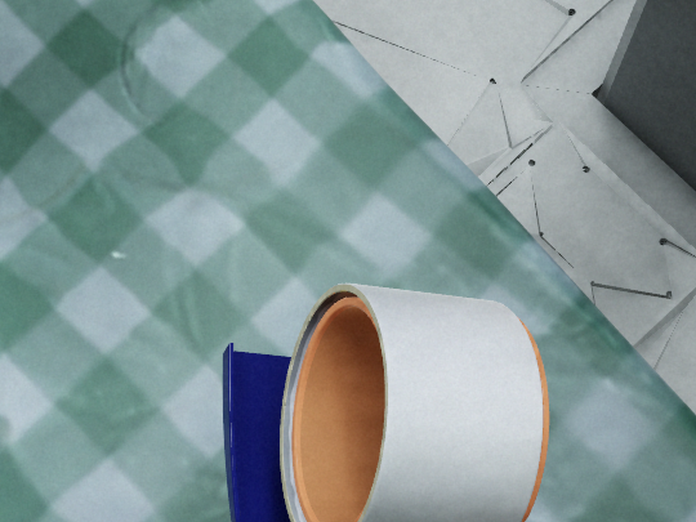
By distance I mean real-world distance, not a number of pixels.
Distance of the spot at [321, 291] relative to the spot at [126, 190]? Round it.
approx 10 cm

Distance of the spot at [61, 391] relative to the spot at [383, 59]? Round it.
approx 36 cm

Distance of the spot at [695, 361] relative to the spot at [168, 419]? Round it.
approx 35 cm

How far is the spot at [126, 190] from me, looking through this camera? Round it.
The spot at [126, 190] sits about 78 cm away.

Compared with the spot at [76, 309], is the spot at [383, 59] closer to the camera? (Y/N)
N

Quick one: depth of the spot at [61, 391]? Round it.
75 cm, roughly.

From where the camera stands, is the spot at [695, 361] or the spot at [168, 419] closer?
Looks like the spot at [168, 419].

